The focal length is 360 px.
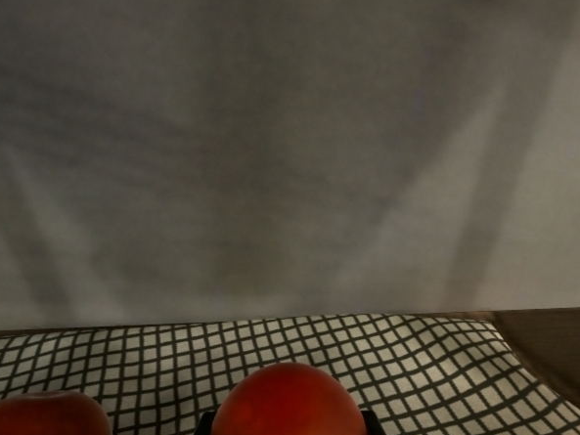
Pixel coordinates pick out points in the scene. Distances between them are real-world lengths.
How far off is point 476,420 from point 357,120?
0.204 m

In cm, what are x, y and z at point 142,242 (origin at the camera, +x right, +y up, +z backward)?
(-13.4, -2.3, -32.3)

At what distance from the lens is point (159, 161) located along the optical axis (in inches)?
11.21

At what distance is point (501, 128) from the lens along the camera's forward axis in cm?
28.5

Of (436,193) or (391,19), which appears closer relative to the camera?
(391,19)

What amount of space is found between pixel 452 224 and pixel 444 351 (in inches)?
5.85

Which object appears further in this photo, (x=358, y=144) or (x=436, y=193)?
(x=436, y=193)

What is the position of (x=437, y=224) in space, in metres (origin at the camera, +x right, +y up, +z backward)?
(0.133, -0.007, -0.329)

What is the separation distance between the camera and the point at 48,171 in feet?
0.932

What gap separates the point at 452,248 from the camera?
1.128ft

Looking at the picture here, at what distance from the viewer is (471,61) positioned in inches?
10.18

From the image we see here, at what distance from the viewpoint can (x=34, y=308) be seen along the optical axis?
357 millimetres

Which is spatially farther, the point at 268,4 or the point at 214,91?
the point at 214,91

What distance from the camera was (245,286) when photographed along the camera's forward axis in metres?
0.356

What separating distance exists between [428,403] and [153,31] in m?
0.278

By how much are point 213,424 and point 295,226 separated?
21.0 centimetres

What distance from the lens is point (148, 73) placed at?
25.2cm

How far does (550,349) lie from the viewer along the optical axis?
230 mm

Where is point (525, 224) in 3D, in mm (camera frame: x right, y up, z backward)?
(215, -7, -333)

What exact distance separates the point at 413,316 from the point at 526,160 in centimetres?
16.8

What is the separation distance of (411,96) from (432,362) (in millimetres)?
184

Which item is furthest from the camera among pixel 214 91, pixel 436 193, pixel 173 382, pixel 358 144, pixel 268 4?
pixel 436 193

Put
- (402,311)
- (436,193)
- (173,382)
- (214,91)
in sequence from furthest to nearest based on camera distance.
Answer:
(402,311)
(436,193)
(214,91)
(173,382)
